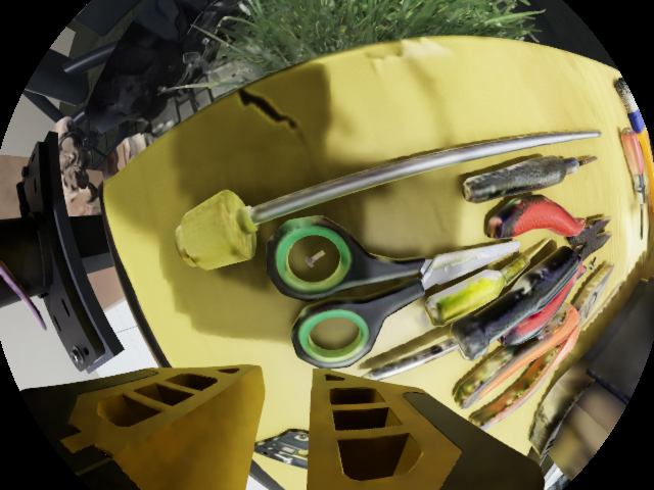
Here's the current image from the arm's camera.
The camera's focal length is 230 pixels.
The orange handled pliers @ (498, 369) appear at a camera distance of 9.4 centimeters.
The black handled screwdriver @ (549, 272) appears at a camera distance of 8.1 centimeters.
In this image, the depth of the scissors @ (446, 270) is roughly 9.5 centimeters.
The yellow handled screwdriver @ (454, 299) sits 8.8 centimeters from the camera.
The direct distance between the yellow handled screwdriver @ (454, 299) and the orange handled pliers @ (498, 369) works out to 6.2 centimeters.
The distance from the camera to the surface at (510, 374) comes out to 9.2 centimeters.
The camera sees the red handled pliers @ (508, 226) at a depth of 8.4 centimeters.
